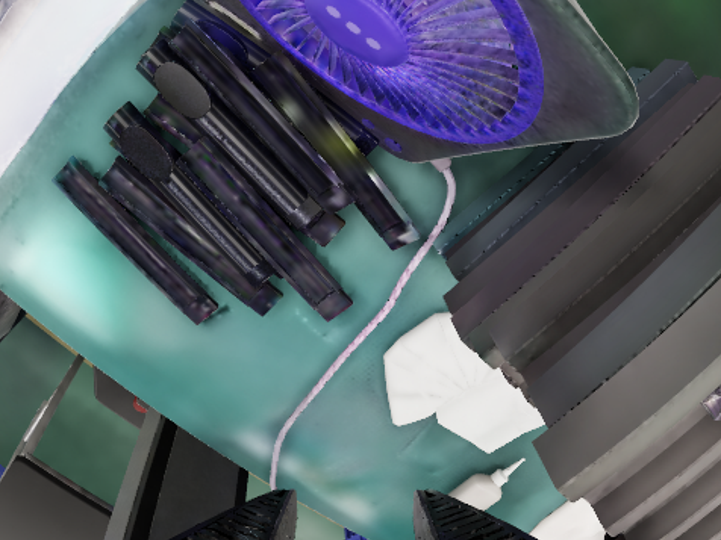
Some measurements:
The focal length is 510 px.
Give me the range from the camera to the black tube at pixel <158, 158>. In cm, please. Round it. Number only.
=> 26
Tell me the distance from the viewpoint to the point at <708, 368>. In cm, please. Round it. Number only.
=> 11
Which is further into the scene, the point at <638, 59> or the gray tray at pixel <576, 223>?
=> point at <638, 59>
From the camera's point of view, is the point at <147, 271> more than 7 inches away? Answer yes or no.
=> yes
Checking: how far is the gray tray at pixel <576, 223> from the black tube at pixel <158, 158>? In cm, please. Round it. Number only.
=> 21
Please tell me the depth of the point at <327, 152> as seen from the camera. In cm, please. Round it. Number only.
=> 27
